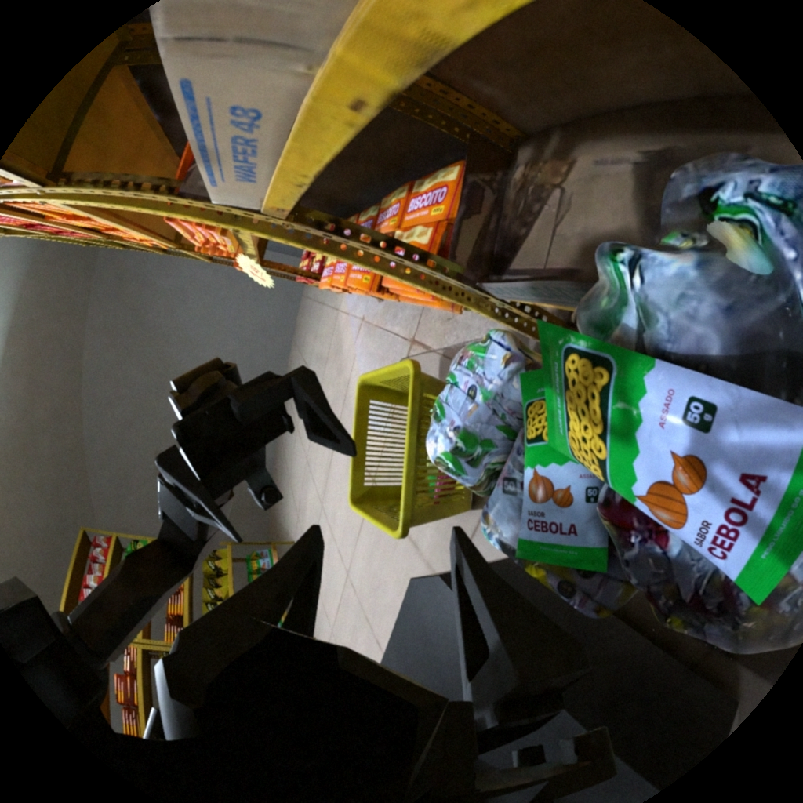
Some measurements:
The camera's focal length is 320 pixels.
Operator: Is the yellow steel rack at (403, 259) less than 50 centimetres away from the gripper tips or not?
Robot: Yes
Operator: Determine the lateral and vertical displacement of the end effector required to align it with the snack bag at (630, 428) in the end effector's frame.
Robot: Right by 13 centimetres / up by 3 centimetres
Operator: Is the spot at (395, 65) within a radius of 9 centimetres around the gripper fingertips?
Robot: No
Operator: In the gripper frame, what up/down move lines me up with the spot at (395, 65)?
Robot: Up by 17 centimetres
